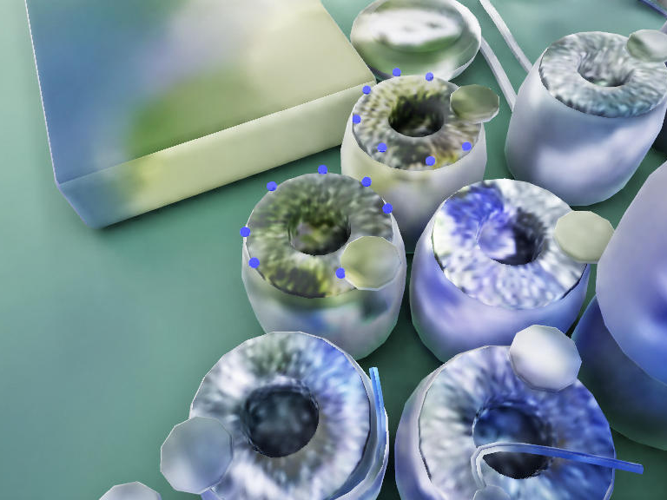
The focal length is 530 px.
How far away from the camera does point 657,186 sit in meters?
0.105

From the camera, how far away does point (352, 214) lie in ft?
0.505

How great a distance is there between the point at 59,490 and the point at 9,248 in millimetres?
101

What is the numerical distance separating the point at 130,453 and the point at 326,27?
0.596 ft

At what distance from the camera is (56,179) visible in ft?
0.629

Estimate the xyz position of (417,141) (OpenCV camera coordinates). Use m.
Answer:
(0.027, -0.035, 0.168)

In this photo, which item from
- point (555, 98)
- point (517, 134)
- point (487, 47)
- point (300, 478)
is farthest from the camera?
point (487, 47)

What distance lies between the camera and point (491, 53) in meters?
0.255

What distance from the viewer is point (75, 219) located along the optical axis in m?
0.221

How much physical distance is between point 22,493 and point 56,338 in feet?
0.168

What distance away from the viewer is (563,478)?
112 millimetres

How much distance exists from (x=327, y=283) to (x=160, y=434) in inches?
3.09

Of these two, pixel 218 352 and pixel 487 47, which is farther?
pixel 487 47

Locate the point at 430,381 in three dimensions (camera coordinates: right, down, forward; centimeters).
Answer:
(2.4, 3.2, 12.8)

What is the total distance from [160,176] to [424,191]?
4.01 inches

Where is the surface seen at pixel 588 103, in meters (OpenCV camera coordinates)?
(0.084, -0.048, 0.173)

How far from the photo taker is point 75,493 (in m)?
0.162

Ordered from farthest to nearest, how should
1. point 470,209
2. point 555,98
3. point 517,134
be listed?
point 517,134 > point 555,98 > point 470,209

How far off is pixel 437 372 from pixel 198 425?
0.057 meters

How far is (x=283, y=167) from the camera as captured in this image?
229mm

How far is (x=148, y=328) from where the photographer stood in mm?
191

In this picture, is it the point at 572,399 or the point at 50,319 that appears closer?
the point at 572,399
